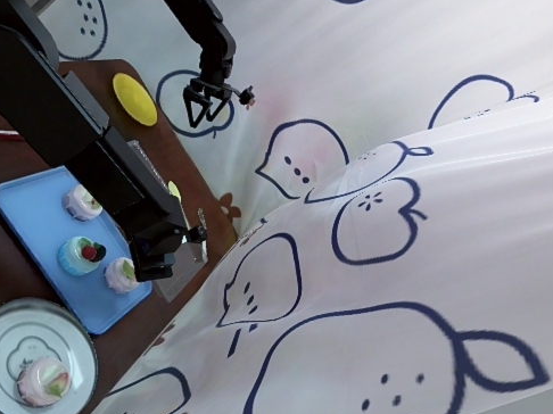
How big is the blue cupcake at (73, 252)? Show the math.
Actual span: about 7.1 cm
Edge pixels: (60, 246), (97, 264)
Apparent span = sqrt((97 - 60)^2 + (264 - 246)^2) = 41 px
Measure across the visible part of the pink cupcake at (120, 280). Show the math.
Actual span: about 6.9 cm
Edge pixels: (115, 259), (124, 293)
Apparent span = sqrt((124 - 115)^2 + (293 - 259)^2) = 35 px
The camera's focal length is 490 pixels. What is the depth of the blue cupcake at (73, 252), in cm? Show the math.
Distance = focal length * actual span / apparent span = 490 * 7.1 / 41 = 84.9 cm
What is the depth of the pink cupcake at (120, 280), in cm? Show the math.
Distance = focal length * actual span / apparent span = 490 * 6.9 / 35 = 96.6 cm
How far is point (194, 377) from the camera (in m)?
0.782
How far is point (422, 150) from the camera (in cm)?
87.7
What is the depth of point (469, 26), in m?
1.140
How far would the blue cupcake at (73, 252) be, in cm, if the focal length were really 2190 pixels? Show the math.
Distance = focal length * actual span / apparent span = 2190 * 7.1 / 41 = 379.2 cm
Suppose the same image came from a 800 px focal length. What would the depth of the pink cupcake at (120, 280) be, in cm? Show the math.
Distance = focal length * actual span / apparent span = 800 * 6.9 / 35 = 157.7 cm
